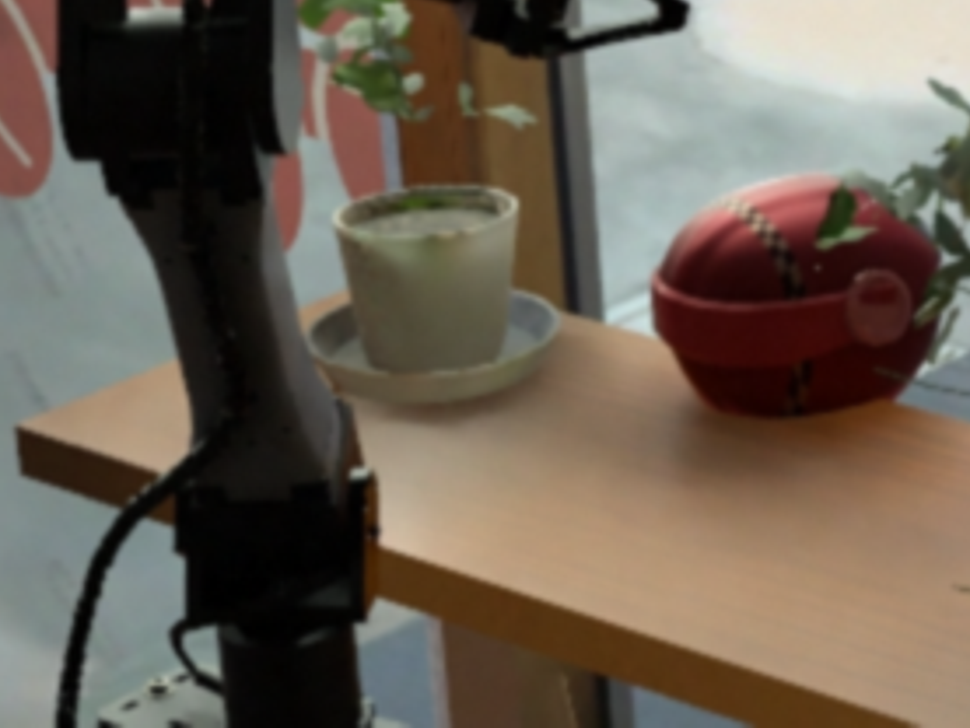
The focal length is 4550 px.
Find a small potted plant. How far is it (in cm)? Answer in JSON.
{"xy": [456, 299], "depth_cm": 250.3}
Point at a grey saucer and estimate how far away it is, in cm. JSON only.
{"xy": [530, 330], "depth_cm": 257.7}
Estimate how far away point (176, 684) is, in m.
2.13
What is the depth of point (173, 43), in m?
1.85
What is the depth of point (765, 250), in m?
2.41
